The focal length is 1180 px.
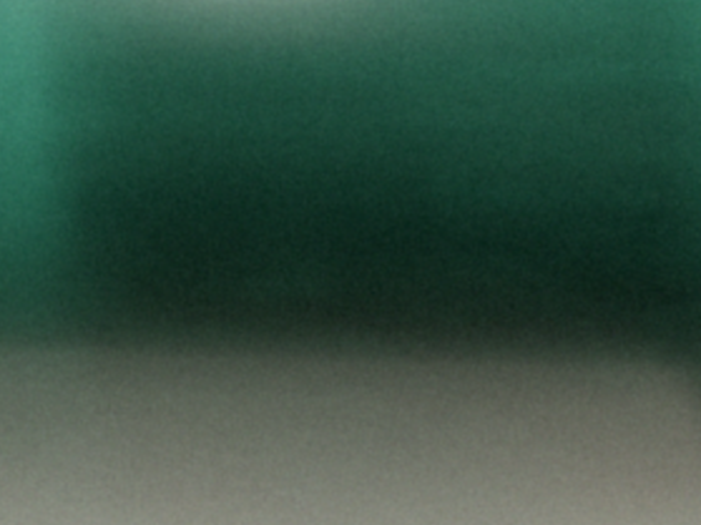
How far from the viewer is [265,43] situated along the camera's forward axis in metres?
0.069

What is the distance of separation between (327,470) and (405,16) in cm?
4.0

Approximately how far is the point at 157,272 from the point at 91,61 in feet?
0.045

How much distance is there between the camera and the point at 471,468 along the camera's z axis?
3.67 inches

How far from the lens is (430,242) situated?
72 millimetres

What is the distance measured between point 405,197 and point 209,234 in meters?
0.012

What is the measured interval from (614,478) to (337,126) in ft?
0.135

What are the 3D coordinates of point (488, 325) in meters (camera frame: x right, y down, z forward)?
(0.009, 0.004, 0.076)

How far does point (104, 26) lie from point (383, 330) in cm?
2.6

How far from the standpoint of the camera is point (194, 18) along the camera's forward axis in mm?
68

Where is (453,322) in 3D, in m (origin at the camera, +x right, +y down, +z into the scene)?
(0.006, 0.004, 0.076)

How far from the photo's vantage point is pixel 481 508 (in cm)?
10.0

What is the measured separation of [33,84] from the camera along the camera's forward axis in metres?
0.068

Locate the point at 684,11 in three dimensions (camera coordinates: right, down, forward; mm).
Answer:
(19, -14, 70)

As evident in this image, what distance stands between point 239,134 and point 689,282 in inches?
1.13

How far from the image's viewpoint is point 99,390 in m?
0.083

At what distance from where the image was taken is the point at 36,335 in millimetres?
76

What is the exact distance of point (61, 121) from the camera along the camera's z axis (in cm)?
6.8
